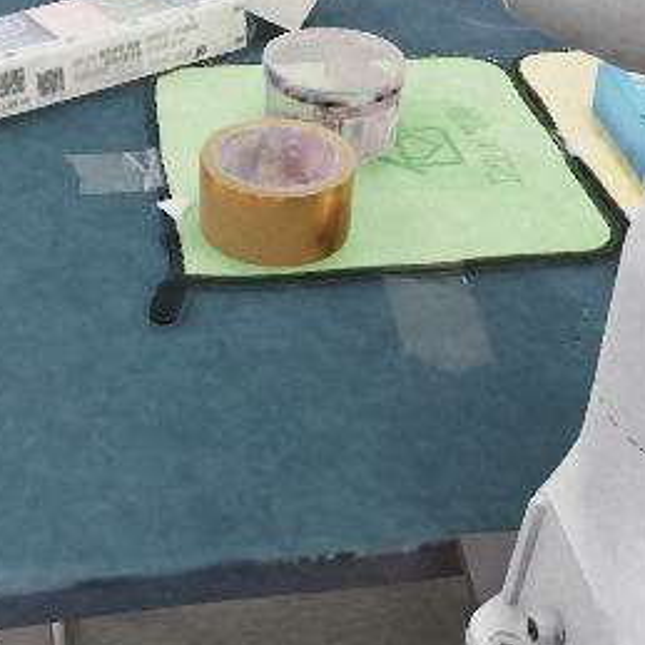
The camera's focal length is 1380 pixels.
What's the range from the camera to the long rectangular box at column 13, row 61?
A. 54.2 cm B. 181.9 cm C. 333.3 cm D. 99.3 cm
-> D. 99.3 cm
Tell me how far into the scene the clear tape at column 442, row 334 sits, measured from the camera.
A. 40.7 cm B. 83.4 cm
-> B. 83.4 cm
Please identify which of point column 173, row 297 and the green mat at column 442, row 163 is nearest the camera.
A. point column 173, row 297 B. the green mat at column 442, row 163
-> A. point column 173, row 297
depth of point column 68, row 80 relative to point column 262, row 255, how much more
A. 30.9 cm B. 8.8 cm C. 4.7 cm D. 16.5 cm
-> D. 16.5 cm
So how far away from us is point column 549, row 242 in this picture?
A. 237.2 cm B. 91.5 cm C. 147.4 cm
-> B. 91.5 cm
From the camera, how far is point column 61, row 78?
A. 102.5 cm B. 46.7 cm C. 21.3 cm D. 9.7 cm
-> A. 102.5 cm
